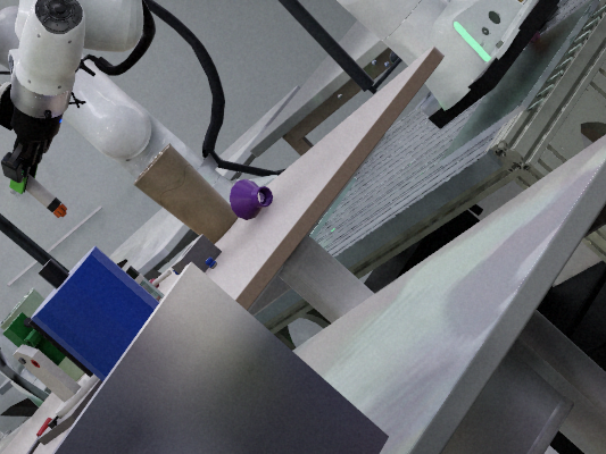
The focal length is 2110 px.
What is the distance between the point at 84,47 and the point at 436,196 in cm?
57.6

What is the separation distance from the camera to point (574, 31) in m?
3.127

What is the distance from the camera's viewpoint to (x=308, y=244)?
9.436ft

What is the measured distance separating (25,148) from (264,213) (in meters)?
0.369

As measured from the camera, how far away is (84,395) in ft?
10.284

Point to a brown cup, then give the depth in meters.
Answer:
(184,193), 3.335 meters

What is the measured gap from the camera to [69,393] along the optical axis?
3161 mm

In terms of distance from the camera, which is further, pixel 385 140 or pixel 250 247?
pixel 385 140

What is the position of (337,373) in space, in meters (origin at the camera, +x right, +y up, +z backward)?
(0.028, -0.121, -1.735)

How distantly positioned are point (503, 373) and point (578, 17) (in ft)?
5.045

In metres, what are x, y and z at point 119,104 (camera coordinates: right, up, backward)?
(-0.323, 0.216, -3.719)

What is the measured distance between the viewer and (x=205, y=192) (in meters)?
3.347

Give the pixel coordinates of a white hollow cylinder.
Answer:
(42, 196)

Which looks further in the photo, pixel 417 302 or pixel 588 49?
pixel 588 49

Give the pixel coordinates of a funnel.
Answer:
[246, 199]

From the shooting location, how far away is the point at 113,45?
3.084 meters

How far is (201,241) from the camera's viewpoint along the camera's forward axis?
317.6cm

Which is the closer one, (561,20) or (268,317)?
(561,20)

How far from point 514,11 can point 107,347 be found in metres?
0.826

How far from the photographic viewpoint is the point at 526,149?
119.27 inches
